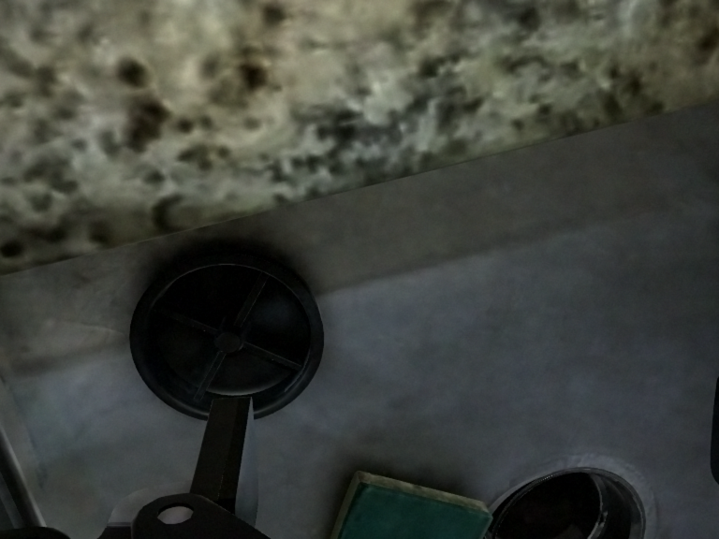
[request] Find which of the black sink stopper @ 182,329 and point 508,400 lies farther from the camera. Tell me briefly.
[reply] Probably point 508,400.
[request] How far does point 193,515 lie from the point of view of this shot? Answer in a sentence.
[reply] I'd estimate 4.3 inches.
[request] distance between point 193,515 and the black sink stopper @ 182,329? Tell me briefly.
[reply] About 10.3 inches, straight-line.
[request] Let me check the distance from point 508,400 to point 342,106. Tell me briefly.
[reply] Just about 10.4 inches.
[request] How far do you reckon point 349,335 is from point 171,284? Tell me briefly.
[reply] ~3.5 inches
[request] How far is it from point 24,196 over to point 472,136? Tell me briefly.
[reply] Roughly 4.3 inches in a straight line.
